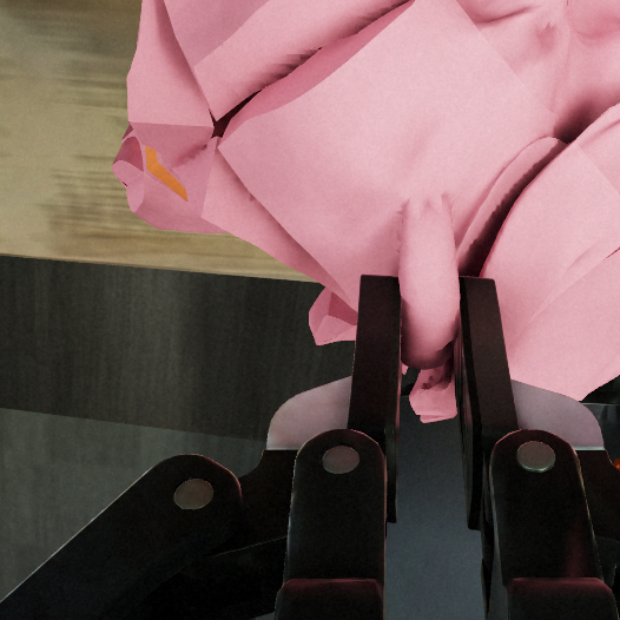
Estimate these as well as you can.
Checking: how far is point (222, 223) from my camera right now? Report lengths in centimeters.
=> 18.9 cm
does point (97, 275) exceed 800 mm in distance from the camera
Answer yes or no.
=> yes
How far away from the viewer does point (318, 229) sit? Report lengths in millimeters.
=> 177 mm
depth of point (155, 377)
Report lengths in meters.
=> 1.563 m
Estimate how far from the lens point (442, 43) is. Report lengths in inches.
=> 5.9 in
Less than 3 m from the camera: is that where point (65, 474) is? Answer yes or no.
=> yes
